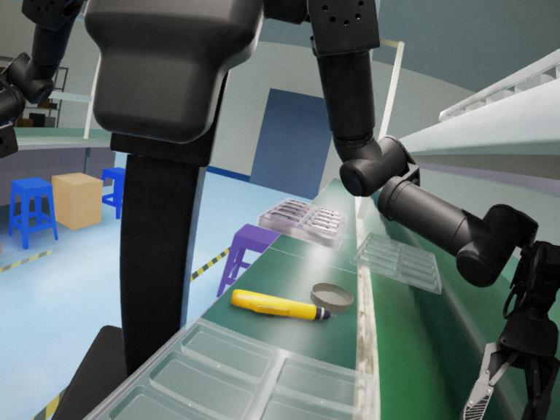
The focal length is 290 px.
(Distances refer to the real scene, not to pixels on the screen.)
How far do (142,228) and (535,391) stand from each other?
0.67m

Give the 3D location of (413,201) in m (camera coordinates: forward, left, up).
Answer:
(0.443, -0.218, 0.014)

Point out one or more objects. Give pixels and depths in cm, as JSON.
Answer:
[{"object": "clear tray", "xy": [385, 262], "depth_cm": 98.0}, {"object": "grey round dish", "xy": [337, 295], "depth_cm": 70.4}]

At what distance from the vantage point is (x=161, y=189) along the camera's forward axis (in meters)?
0.52

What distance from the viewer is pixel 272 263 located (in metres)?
0.81

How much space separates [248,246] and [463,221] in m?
1.44

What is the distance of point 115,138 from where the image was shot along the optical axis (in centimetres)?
44.4

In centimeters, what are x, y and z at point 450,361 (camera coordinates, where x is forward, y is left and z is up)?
(52.0, -38.6, -34.3)

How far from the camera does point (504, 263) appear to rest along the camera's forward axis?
12.90 inches

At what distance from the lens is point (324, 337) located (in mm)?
524

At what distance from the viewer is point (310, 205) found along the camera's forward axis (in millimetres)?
1466

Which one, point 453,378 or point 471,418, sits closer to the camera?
point 471,418

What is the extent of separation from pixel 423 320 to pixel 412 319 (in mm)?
38

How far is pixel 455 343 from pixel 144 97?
2.734 feet

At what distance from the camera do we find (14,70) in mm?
405

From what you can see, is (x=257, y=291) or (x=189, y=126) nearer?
(x=189, y=126)

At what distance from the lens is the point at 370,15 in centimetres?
30.0

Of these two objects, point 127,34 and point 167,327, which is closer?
point 127,34
